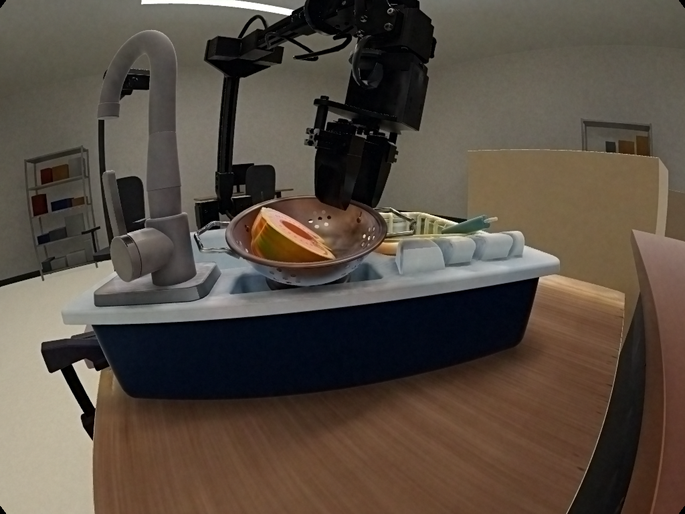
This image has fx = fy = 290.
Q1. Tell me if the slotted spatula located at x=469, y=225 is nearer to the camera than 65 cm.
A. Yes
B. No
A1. A

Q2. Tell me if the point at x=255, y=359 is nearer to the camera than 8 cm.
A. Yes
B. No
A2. B

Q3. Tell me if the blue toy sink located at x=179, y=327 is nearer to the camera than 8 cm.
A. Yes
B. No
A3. B

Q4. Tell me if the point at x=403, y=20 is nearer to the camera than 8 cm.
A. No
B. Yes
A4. A

